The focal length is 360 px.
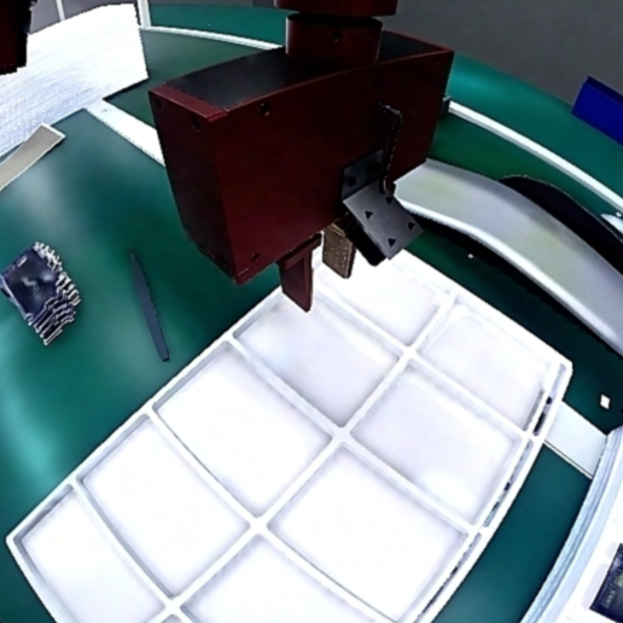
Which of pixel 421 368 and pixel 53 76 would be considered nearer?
pixel 421 368

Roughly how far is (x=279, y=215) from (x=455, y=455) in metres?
0.192

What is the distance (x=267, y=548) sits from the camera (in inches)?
7.36

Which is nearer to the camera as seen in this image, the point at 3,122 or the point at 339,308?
the point at 339,308

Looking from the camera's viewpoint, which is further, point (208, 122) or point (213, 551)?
point (213, 551)

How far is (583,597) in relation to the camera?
0.143 metres

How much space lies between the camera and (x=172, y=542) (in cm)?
18.5

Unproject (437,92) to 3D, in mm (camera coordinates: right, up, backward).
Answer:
(65, 114, -157)

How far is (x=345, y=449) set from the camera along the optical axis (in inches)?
8.80

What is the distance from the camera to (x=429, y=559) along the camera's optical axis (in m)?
0.182

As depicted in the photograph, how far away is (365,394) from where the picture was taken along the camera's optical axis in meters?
0.245

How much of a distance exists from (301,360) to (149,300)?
144 millimetres

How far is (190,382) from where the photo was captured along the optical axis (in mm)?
247

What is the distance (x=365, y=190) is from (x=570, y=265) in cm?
29.4

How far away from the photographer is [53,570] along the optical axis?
16.1cm

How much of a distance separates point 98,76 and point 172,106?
0.704 m

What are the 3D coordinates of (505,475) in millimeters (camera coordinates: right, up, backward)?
(127, -110, -202)
